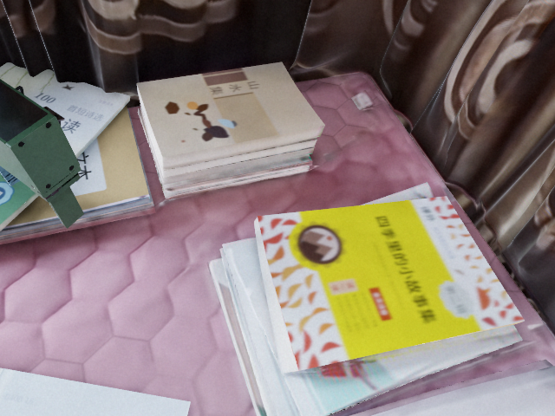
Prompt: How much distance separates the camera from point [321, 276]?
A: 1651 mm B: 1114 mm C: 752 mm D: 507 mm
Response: D

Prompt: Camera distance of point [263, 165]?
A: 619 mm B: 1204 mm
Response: A

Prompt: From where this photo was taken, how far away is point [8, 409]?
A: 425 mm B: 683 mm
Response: A

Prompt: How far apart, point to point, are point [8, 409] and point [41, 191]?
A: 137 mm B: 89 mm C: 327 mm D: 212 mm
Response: D

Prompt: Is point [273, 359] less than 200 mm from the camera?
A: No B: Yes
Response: A

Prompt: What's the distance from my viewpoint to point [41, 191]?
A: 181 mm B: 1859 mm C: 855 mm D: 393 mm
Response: D

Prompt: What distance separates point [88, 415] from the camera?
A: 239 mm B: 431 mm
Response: B

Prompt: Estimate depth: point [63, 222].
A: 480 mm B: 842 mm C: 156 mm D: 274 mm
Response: A

